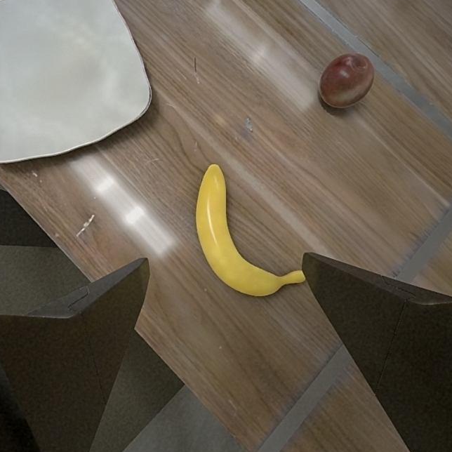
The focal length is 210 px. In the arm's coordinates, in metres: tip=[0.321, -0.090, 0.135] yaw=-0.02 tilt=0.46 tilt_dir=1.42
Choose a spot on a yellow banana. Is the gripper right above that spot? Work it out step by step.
Yellow banana: pixel (237, 275)
Spot straight below the gripper: (208, 258)
Offset right in the picture: about 0.028 m
Offset up in the picture: about -0.018 m
Picture right, in the arm's axes = (cos(yaw), sin(yaw)) = (cos(-0.02), sin(-0.02)) = (1.000, -0.020)
Picture up, in the arm's axes = (-sin(yaw), cos(yaw)) = (0.020, 1.000)
Move = offset right * picture right + offset up * picture up = 0.028 * (1.000, -0.020) + (-0.018) * (0.020, 1.000) = (0.028, -0.019) m
Target = tip + move = (0.321, -0.090) + (0.028, -0.019) = (0.349, -0.109) m
Length of the move = sqrt(0.028^2 + (-0.019)^2) = 0.034 m
Lined up (within 0.02 m)? 0.034 >= 0.02, so no
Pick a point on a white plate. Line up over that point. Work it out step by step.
White plate: pixel (49, 95)
Spot straight below the gripper: (208, 258)
Offset right in the picture: about -0.187 m
Offset up in the picture: about 0.202 m
Picture right, in the arm's axes = (cos(yaw), sin(yaw)) = (cos(-0.02), sin(-0.02)) = (1.000, -0.020)
Picture up, in the arm's axes = (-sin(yaw), cos(yaw)) = (0.020, 1.000)
Move = offset right * picture right + offset up * picture up = -0.187 * (1.000, -0.020) + 0.202 * (0.020, 1.000) = (-0.183, 0.206) m
Target = tip + move = (0.321, -0.090) + (-0.183, 0.206) = (0.138, 0.116) m
Length of the move = sqrt((-0.183)^2 + 0.206^2) = 0.276 m
Lined up to begin with (within 0.02 m)? 0.276 >= 0.02, so no
